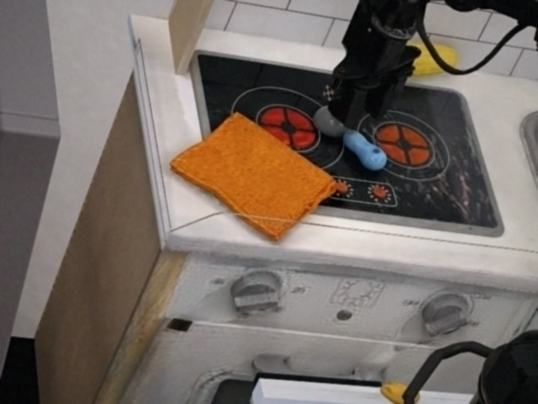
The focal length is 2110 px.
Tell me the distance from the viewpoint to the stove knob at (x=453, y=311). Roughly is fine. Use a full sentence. Along the camera's viewing axis, the stove knob at (x=453, y=311) is 1.9 metres out.
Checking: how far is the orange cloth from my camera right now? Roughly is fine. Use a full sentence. Looking through the camera, the orange cloth is about 1.8 metres away.
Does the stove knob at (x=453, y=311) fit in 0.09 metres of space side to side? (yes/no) yes
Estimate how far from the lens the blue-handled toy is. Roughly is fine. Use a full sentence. The z-distance from the camera to the blue-handled toy is 1.9 metres.
